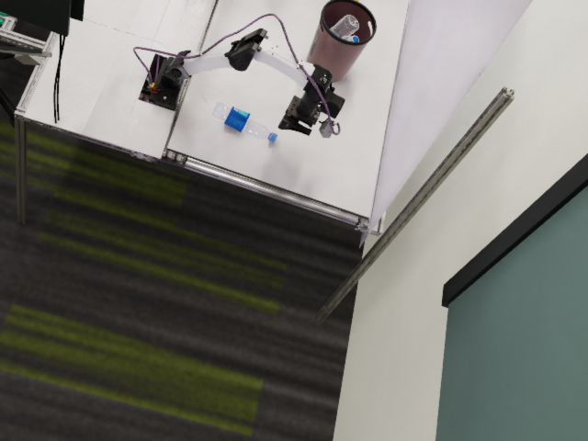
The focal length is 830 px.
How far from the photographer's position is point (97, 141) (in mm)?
2671

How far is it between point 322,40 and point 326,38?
34 mm

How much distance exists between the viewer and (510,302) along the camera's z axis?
6.488 ft

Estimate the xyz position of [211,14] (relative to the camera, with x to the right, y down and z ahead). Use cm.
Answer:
(-29.9, -75.1, 303.1)

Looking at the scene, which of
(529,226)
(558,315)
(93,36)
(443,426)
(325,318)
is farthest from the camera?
(325,318)

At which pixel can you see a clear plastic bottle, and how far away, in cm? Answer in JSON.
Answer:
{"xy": [237, 116], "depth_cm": 277.4}

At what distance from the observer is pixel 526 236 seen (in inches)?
78.42

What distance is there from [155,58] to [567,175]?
1.592 metres

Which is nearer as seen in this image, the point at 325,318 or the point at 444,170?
the point at 444,170

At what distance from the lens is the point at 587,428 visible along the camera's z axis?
150.6 centimetres

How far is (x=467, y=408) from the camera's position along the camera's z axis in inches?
80.20

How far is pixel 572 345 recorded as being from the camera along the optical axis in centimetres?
164.2

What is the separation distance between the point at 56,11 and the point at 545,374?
145.3 centimetres

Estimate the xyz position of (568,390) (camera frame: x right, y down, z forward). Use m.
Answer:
(0.530, 0.329, 1.608)

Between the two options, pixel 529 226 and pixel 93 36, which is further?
pixel 93 36

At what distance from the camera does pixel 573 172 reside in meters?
1.831

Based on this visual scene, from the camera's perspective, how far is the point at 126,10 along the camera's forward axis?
290.5 centimetres

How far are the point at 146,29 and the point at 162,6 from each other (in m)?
0.124
